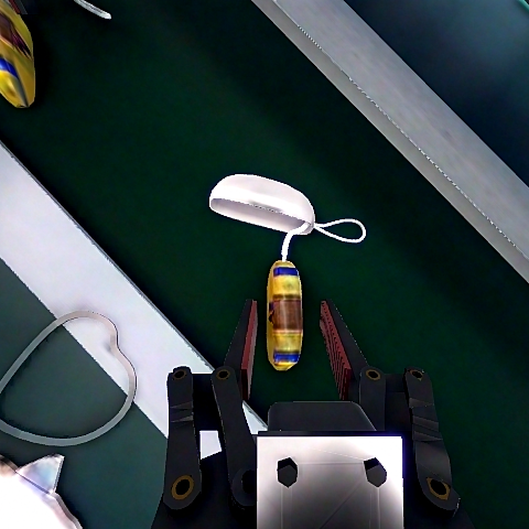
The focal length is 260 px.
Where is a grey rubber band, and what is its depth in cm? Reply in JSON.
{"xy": [4, 428], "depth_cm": 15.5}
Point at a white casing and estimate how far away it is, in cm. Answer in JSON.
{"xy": [283, 202], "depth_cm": 21.9}
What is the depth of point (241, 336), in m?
0.15
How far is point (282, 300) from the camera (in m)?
0.19
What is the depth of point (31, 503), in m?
0.15
